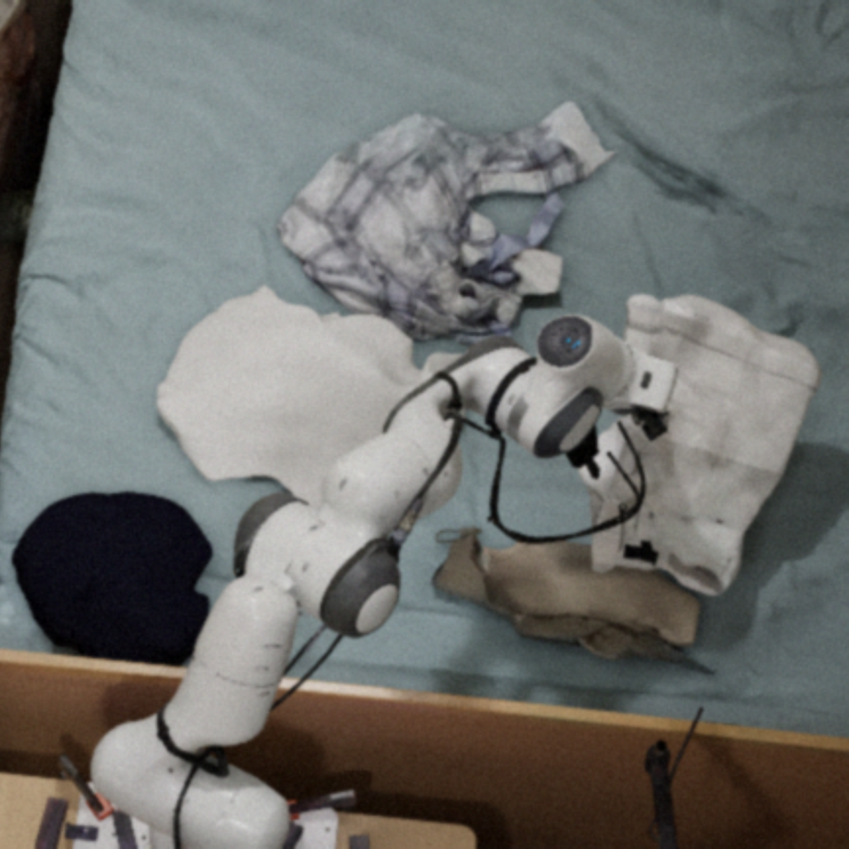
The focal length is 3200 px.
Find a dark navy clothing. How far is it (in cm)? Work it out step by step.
Pixel: (128, 578)
Edges: (14, 565), (196, 583)
Size in the image = sqrt((196 - 14)^2 + (583 - 565)^2) = 183 px
Actual size ≈ 25.5 cm
Depth = focal length * actual size / size in the image = 3200 * 25.5 / 183 = 445.9 cm
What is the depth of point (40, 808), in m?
4.27
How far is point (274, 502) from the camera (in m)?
3.81
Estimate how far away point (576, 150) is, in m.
4.69
